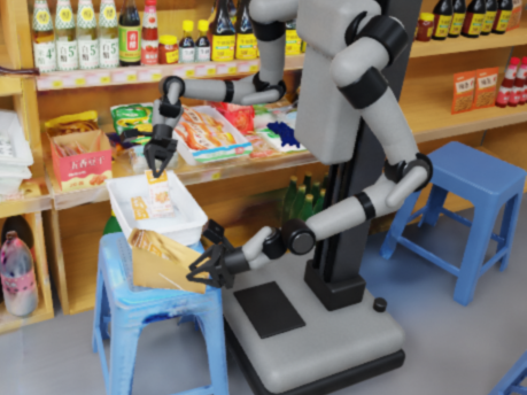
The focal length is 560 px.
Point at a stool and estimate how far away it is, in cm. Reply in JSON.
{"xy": [466, 181], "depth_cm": 196.0}
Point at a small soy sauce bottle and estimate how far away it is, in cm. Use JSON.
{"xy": [188, 46], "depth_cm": 175.1}
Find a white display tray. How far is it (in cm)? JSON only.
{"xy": [224, 124], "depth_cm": 203.3}
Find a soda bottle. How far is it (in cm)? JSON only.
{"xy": [18, 286], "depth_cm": 175.4}
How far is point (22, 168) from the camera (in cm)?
160.3
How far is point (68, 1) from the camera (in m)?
1.550
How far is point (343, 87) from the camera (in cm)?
113.9
